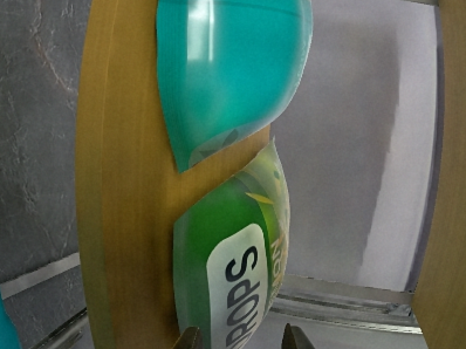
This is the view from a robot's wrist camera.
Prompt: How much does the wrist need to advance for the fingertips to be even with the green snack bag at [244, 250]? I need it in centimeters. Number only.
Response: 4.3

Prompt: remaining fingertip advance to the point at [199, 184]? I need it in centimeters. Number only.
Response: 5.8

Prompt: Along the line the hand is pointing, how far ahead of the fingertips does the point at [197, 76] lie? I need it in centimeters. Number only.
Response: 4.1

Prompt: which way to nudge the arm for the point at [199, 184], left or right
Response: left

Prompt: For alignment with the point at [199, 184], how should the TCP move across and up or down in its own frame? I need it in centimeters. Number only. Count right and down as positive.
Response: [-1.9, -3.4]

